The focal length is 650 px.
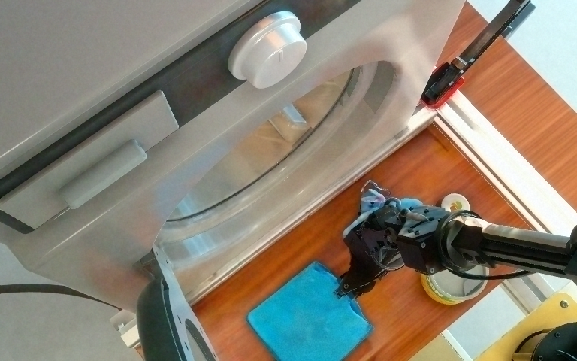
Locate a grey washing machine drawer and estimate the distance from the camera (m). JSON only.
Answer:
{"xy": [87, 178], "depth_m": 0.351}

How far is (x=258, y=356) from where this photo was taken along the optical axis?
2.437ft

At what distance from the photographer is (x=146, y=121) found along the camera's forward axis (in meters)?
0.354

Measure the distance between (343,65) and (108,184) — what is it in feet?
0.626

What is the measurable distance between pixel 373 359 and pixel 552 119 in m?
0.379

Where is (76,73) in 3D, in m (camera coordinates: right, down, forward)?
(-0.103, -0.052, 0.313)

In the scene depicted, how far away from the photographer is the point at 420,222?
537 millimetres

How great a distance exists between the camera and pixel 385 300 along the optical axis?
2.493 ft

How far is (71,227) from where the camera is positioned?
0.392m

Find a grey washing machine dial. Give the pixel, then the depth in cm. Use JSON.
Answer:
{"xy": [279, 50], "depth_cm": 35.6}

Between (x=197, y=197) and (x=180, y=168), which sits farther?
(x=197, y=197)

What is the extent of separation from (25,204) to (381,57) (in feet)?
0.932

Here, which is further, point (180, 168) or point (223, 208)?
point (223, 208)

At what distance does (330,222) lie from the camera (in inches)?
31.01

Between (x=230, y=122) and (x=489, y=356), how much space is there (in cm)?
43.2

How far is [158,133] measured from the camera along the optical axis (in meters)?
0.375

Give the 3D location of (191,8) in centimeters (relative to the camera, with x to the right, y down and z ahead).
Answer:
(-4.8, -8.6, 32.3)

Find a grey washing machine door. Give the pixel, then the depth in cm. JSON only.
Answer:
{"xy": [181, 335], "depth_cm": 45.5}

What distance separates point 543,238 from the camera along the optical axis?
417 millimetres

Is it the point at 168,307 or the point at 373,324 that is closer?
the point at 168,307
